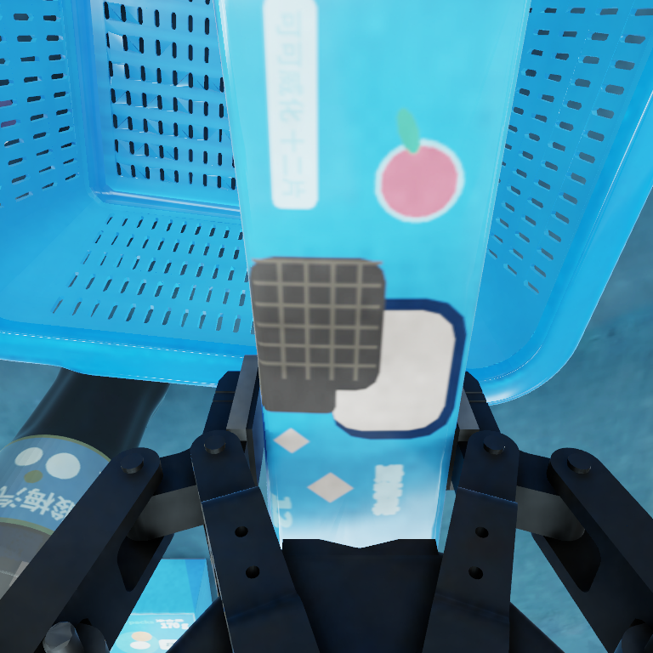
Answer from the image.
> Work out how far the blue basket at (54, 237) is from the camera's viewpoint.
0.249 m.
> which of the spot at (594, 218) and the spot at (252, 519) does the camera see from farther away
The spot at (594, 218).
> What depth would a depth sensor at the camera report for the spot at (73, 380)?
0.275 m.
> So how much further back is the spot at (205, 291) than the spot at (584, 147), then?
0.048 m.
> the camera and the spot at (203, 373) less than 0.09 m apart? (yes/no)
No.
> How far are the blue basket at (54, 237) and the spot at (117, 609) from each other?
0.193 m.
